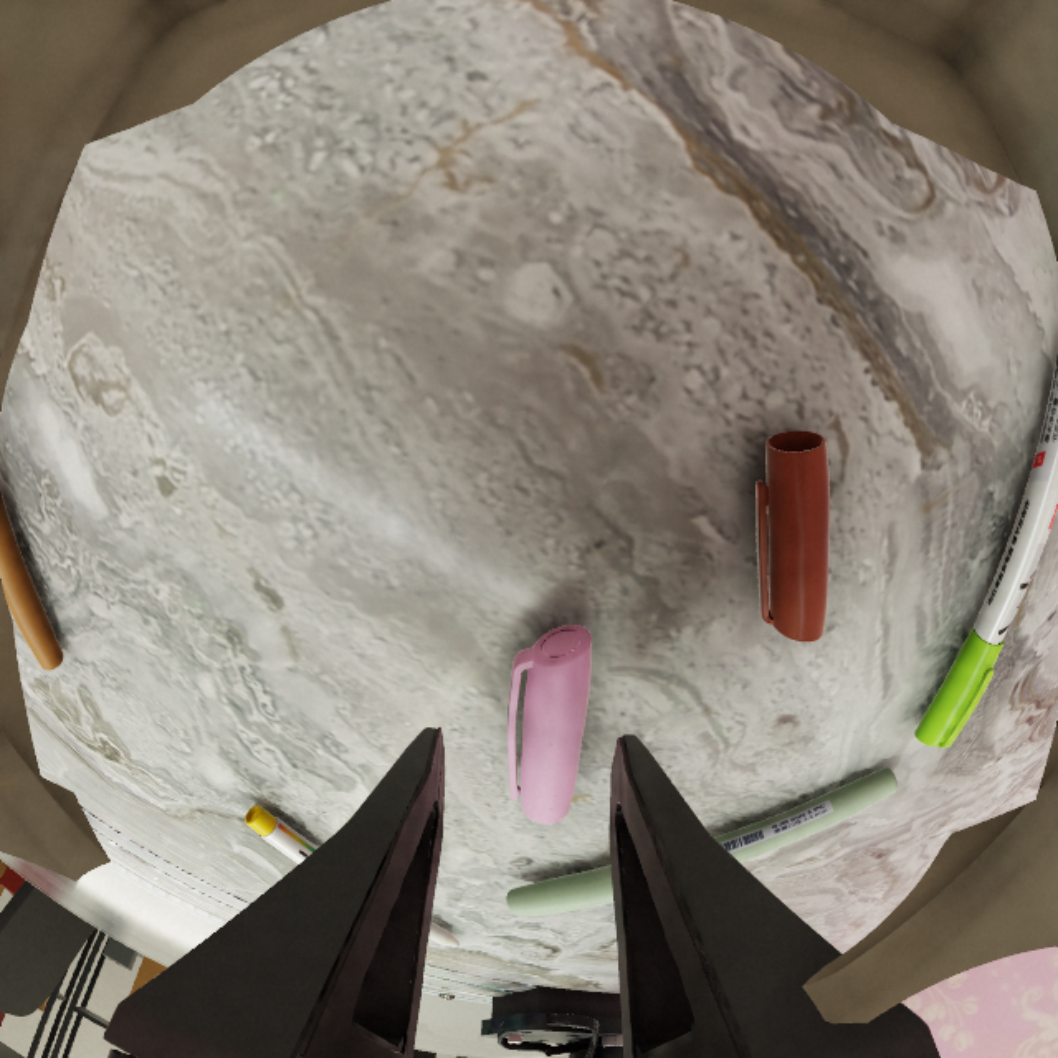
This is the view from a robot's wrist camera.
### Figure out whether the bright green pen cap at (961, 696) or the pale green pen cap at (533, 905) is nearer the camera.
The bright green pen cap.

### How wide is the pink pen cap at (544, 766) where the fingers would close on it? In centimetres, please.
That'd be about 1.6 centimetres.

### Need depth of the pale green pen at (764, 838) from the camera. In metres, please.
Its depth is about 0.132 metres.

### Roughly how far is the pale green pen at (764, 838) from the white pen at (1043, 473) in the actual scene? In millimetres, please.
roughly 132 millimetres

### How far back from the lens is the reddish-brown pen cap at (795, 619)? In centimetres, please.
I'd estimate 8.9 centimetres.

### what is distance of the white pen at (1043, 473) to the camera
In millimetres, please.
77 millimetres from the camera.

